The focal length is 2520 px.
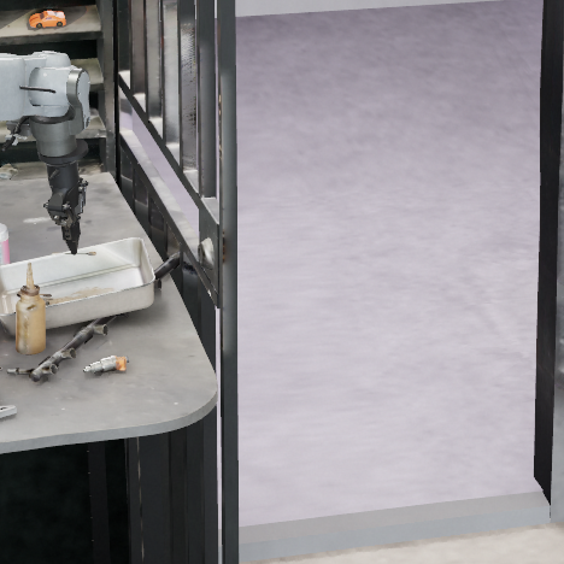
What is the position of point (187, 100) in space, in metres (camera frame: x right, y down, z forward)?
(-0.158, -0.303, 4.221)

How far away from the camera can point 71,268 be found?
4266 mm

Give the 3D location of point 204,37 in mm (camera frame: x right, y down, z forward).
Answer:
(-125, -391, 4043)

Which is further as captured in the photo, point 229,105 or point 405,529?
point 405,529

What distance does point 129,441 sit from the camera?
5062 millimetres

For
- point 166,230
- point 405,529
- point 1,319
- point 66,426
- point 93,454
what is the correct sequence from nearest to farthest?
point 66,426
point 1,319
point 166,230
point 93,454
point 405,529

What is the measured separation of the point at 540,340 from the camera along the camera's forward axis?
17.807ft

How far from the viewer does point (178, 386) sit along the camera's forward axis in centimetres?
391.5

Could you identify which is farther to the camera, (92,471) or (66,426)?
(92,471)

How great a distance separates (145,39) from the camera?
4.46 metres

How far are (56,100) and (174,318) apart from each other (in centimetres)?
49.3

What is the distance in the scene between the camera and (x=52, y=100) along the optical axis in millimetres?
3838

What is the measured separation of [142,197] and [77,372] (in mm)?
814

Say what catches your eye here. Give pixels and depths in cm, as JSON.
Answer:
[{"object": "fuel rail", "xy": [100, 323], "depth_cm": 410.5}, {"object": "tan squeeze bottle", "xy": [34, 311], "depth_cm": 400.3}, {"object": "black barred gate", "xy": [145, 92], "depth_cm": 451.3}]

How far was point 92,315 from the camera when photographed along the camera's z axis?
13.458 feet

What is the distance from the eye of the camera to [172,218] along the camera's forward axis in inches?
172.87

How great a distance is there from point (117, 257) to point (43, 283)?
0.13 meters

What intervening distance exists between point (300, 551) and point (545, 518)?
1.788ft
